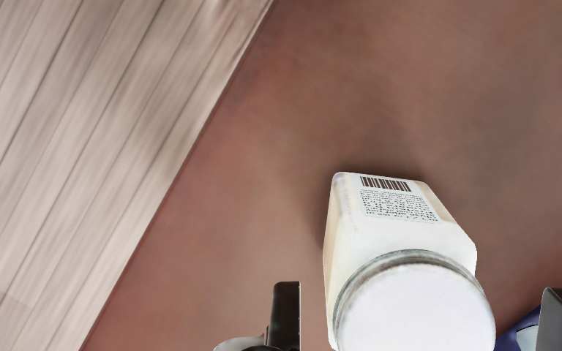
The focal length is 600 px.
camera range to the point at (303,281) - 27.4 cm
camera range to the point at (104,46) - 100.3 cm
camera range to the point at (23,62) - 101.4 cm
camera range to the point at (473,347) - 16.4 cm
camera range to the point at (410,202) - 22.1 cm
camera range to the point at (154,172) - 104.9 cm
